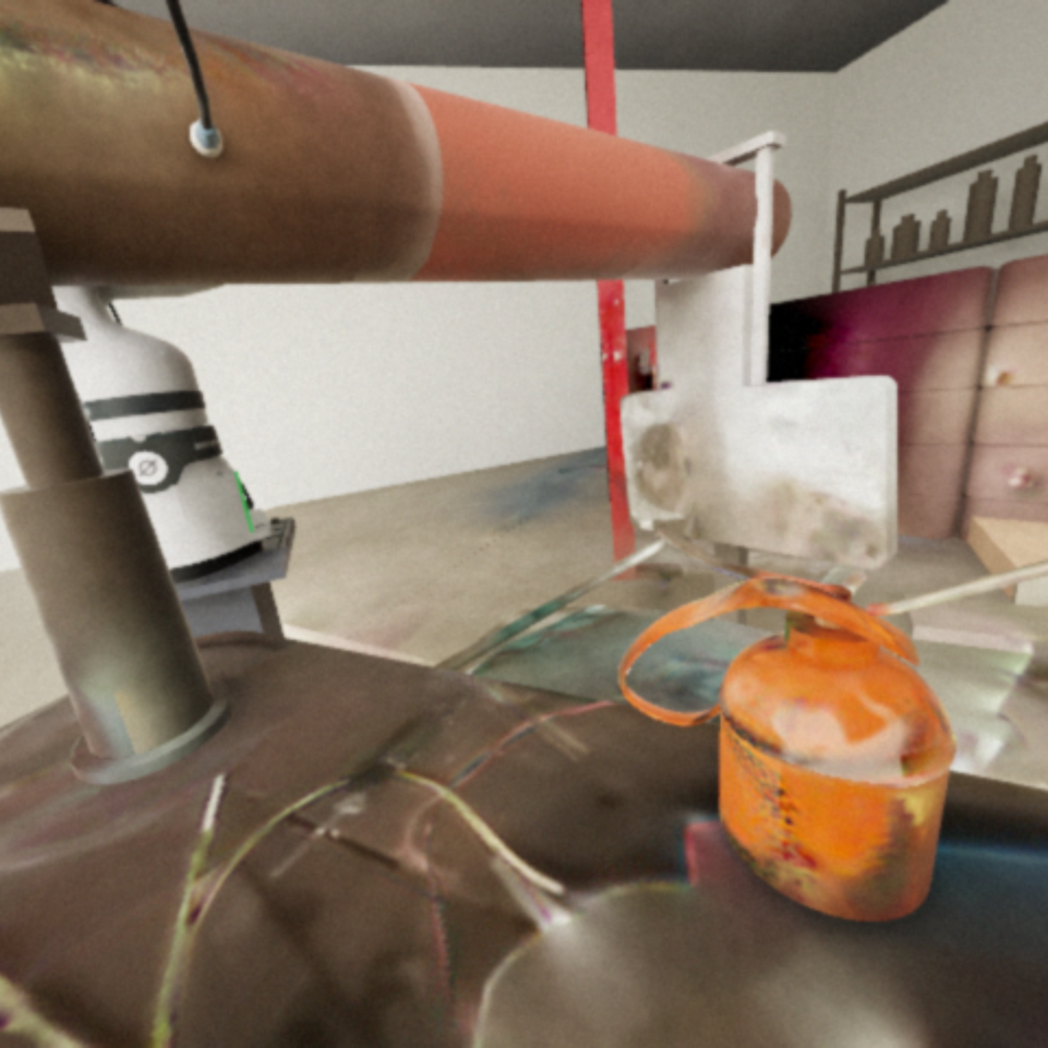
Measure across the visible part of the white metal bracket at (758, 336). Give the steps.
True size ~ 51.4 cm
Edge pixels: (758, 135), (758, 549)
Apparent size = 549 - 135 = 414 px
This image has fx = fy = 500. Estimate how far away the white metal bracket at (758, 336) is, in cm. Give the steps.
Distance = focal length * true size / apparent size = 500 * 51.4 / 414 = 62.1 cm
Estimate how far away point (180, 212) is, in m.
0.266
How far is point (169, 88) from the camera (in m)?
0.244
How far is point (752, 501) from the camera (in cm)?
70.4
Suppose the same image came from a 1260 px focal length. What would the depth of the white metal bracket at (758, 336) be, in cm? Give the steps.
Distance = focal length * true size / apparent size = 1260 * 51.4 / 414 = 156.4 cm
